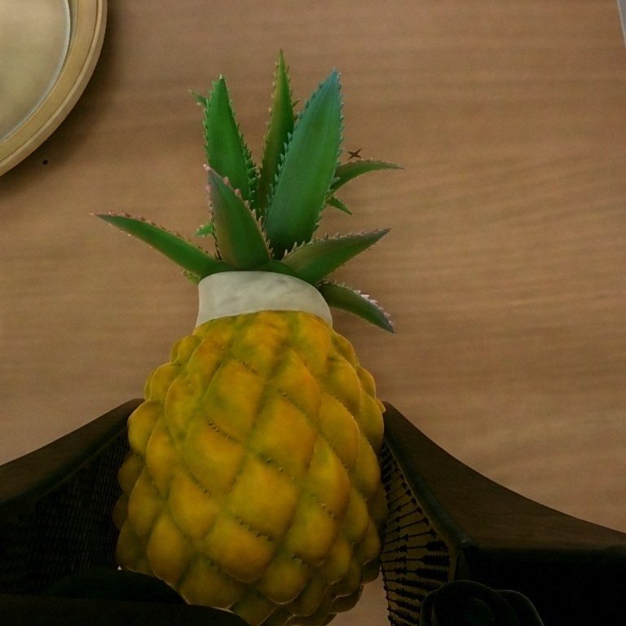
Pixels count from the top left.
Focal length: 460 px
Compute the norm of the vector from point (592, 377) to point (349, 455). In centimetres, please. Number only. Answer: 12.1
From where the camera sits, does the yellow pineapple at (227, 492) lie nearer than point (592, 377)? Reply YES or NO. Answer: YES.
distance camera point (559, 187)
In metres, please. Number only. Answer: 0.178
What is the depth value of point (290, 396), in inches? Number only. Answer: 3.4
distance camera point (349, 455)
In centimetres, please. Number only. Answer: 8.4
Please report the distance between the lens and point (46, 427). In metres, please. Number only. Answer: 0.160
